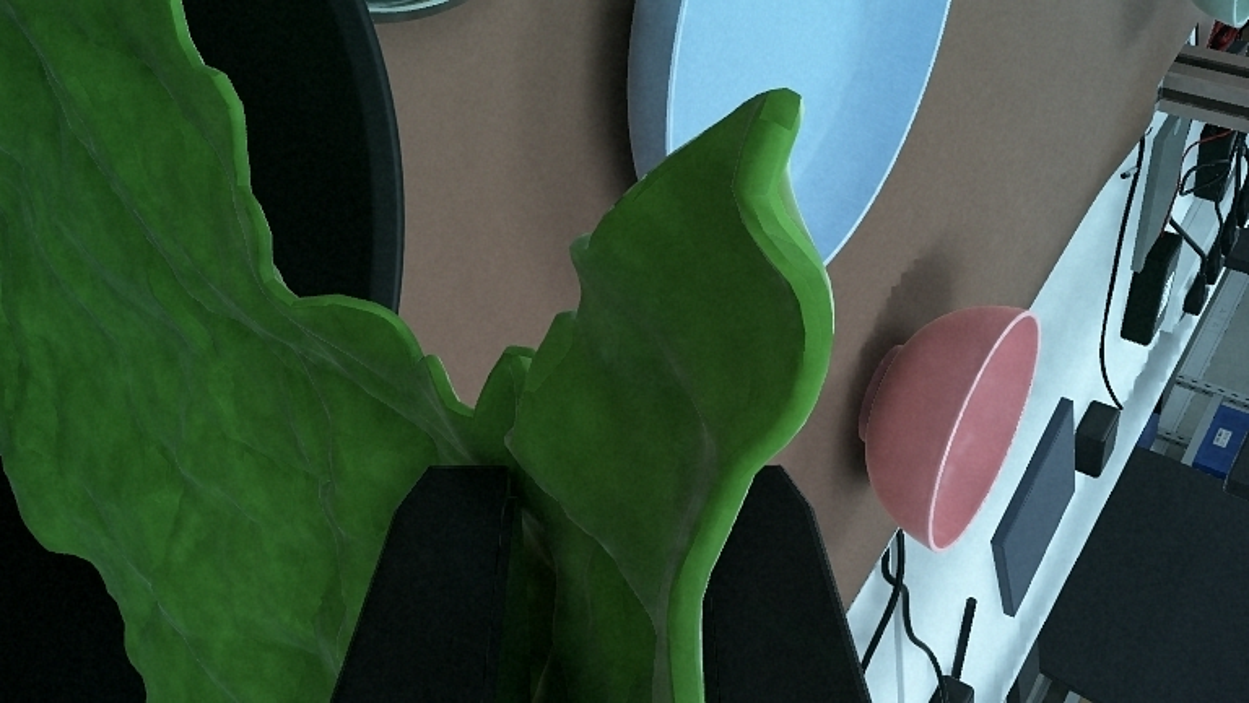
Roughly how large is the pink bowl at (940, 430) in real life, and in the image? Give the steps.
Real size: about 11.7 cm
Edges: (897, 523), (983, 306)
Size in pixels = sqrt((983 - 897)^2 + (523 - 306)^2) = 233 px
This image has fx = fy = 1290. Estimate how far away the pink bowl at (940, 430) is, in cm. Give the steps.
Depth = focal length * real size / size in pixels = 1290 * 11.7 / 233 = 64.8 cm
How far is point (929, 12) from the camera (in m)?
0.502
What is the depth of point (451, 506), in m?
0.082
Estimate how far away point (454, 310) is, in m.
0.357
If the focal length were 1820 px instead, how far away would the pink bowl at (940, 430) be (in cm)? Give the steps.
Depth = focal length * real size / size in pixels = 1820 * 11.7 / 233 = 91.4 cm
